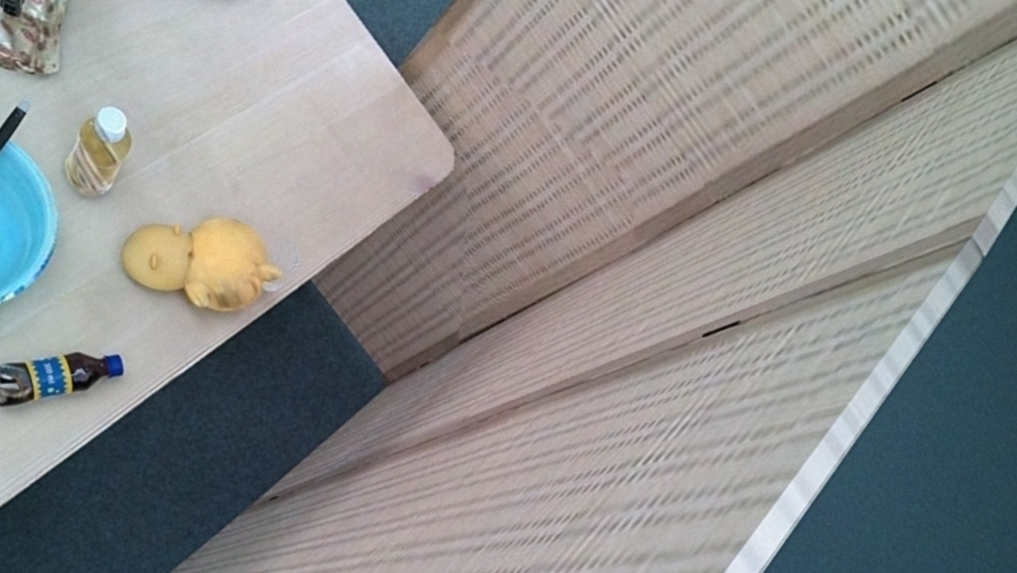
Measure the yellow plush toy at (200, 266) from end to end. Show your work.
Real size ≈ 19.3 cm
Edge pixels: (128, 273), (266, 260)
Apparent size = √((266 − 128)² + (273 − 260)²) = 139 px
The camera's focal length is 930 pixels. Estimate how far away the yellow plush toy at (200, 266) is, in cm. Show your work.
Distance from the camera = focal length × real size ÷ apparent size = 930 × 19.3 ÷ 139 = 129.1 cm
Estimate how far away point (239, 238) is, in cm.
131.3
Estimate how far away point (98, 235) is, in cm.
132.8
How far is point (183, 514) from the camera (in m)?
2.039
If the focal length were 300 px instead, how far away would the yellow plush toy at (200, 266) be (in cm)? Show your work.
Distance from the camera = focal length × real size ÷ apparent size = 300 × 19.3 ÷ 139 = 41.7 cm
